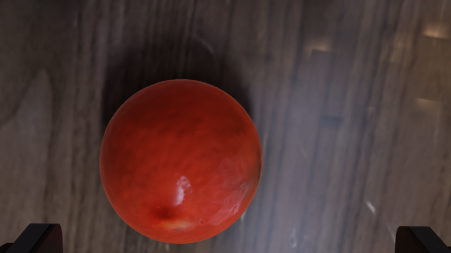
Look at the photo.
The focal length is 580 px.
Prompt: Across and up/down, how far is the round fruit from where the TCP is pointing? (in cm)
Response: 1.3 cm to the left and 0.7 cm up

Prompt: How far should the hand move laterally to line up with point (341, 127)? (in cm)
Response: 4.7 cm to the right

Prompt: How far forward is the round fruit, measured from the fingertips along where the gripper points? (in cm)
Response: around 3.1 cm

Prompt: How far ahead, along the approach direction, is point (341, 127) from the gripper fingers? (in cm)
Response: around 9.1 cm

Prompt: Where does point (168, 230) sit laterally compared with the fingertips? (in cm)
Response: 1.9 cm to the left

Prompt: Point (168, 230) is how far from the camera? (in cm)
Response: around 19.0 cm

